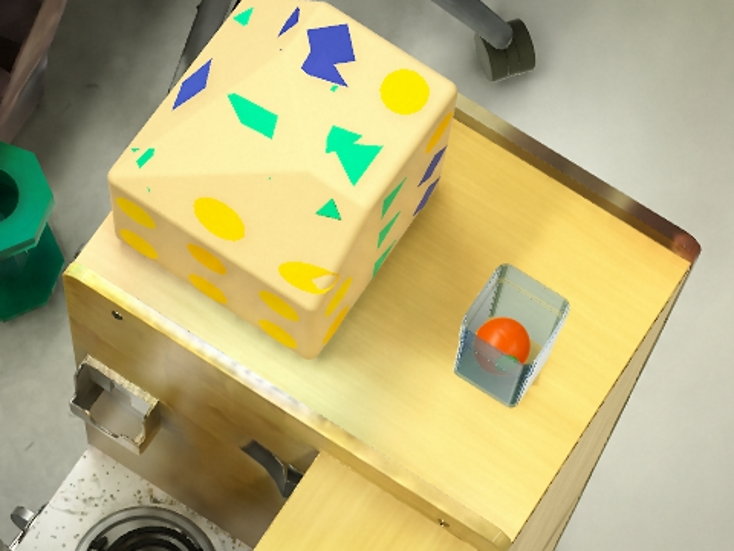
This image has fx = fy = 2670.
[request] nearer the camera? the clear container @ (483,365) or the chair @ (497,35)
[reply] clear container
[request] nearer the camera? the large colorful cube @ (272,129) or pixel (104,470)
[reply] large colorful cube @ (272,129)
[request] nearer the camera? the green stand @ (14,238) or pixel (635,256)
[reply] pixel (635,256)
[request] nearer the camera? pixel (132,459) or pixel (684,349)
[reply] pixel (132,459)
